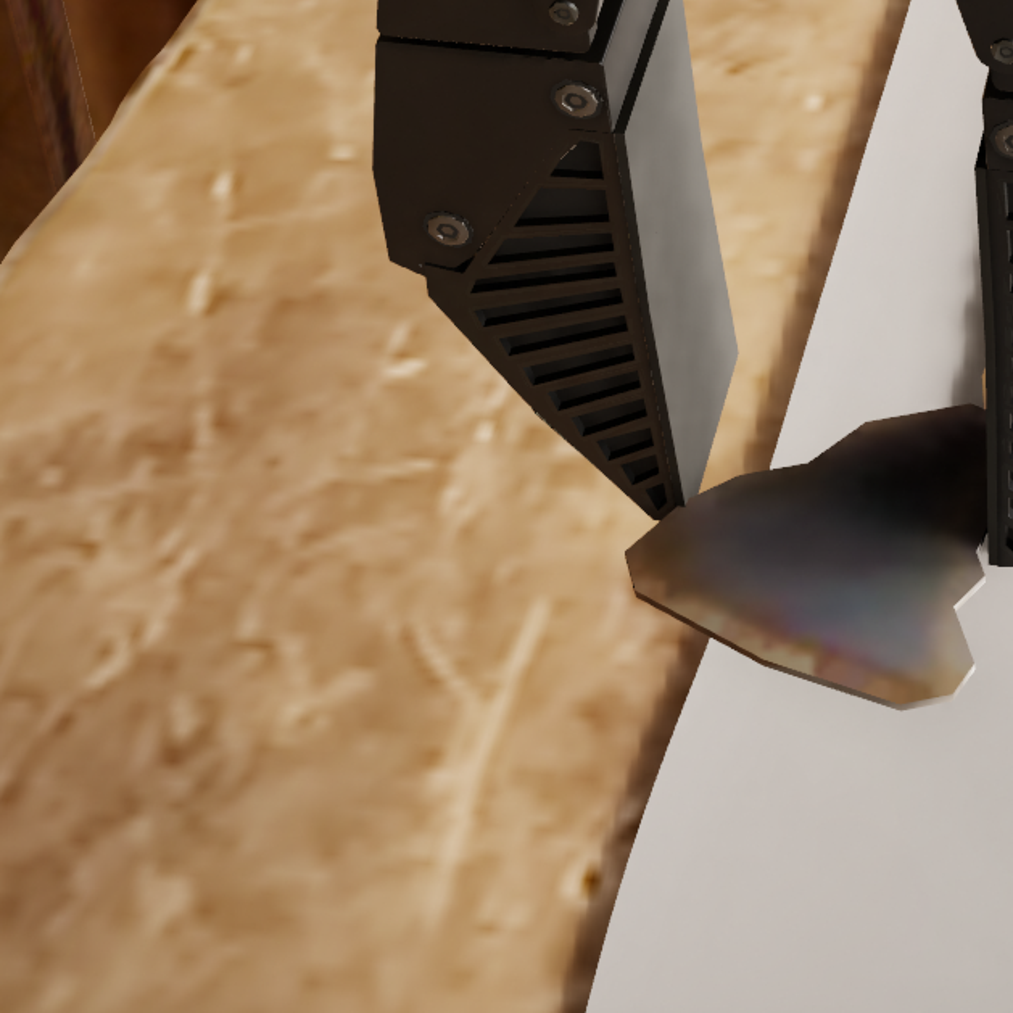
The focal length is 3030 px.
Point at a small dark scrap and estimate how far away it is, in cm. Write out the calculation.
Location: (815, 578)
Edge pixels: (653, 607), (980, 549)
Size in the image = √((980 − 653)² + (607 − 549)²) = 332 px
True size ≈ 3.8 cm
Depth = focal length × true size / size in the image = 3030 × 3.8 / 332 = 34.7 cm
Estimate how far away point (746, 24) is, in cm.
51.1
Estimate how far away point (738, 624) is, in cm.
33.9
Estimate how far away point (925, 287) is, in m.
0.448
